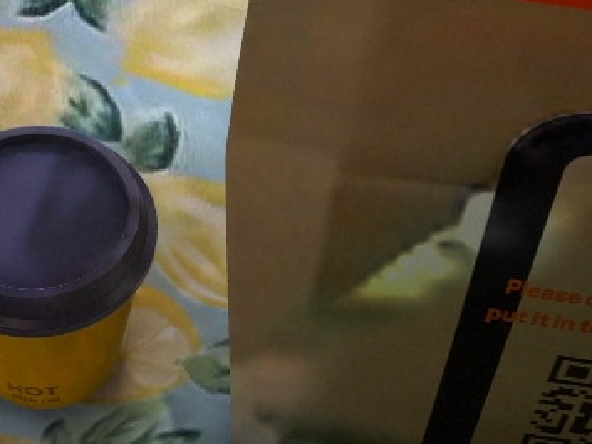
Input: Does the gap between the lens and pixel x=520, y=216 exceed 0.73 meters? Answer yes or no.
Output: No
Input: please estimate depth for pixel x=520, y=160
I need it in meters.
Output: ~0.478 meters
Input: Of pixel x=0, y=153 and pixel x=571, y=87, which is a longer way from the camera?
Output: Pixel x=0, y=153
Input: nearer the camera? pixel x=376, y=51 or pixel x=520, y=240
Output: Pixel x=376, y=51
